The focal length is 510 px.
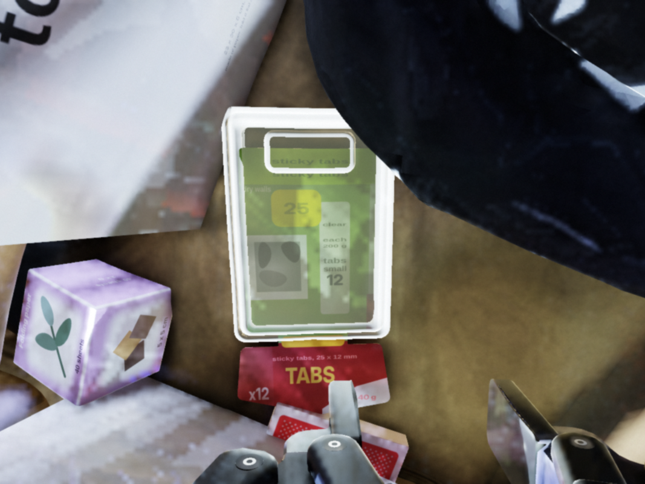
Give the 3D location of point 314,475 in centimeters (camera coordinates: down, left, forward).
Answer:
(4.9, 0.2, 10.8)

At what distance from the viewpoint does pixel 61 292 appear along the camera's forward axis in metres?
0.288

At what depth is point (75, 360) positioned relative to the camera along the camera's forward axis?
288mm

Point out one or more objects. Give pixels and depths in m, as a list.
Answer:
- green blister pack (298, 219): 0.301 m
- small lilac box (109, 330): 0.292 m

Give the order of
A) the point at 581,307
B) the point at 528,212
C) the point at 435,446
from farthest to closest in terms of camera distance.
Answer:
the point at 435,446 → the point at 581,307 → the point at 528,212

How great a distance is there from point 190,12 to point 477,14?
122mm

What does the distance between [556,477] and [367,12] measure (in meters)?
0.184

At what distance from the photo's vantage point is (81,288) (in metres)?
0.295

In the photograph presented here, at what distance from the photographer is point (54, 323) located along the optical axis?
29.3 centimetres

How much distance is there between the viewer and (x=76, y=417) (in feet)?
0.920

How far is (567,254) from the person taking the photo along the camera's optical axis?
0.708ft

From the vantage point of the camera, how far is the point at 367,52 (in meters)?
0.218

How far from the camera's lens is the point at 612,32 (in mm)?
150

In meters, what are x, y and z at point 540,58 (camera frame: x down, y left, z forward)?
(-0.071, -0.084, 0.194)

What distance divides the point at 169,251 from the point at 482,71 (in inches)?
8.21

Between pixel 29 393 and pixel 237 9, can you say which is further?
pixel 29 393

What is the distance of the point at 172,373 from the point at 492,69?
27.6 cm
